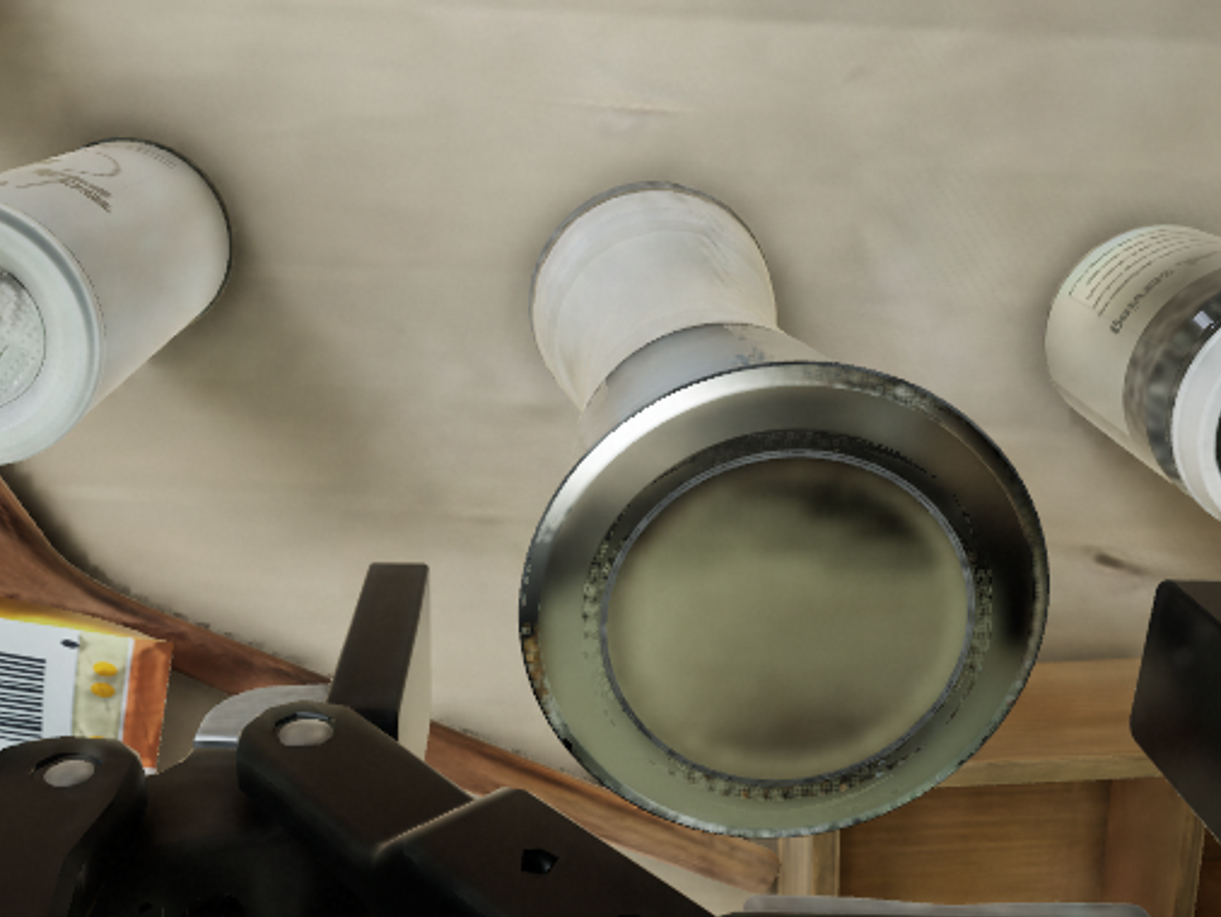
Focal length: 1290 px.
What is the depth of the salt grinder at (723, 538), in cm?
16.1
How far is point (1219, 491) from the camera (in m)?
0.26
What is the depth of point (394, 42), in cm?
31.7
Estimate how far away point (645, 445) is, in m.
0.15
